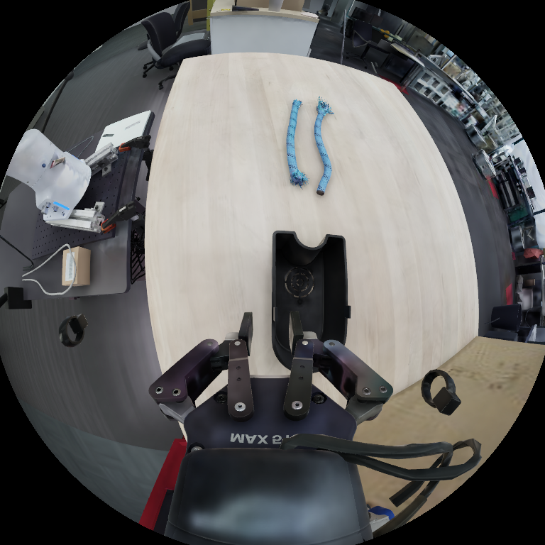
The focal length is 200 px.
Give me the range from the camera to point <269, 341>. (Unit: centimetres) 27.2 cm
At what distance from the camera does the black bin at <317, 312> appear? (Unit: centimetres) 28.2 cm
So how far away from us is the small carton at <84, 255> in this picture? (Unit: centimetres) 32.9 cm
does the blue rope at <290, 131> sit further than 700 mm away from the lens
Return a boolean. False
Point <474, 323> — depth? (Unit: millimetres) 350 mm
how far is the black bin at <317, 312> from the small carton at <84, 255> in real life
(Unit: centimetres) 55.1 cm
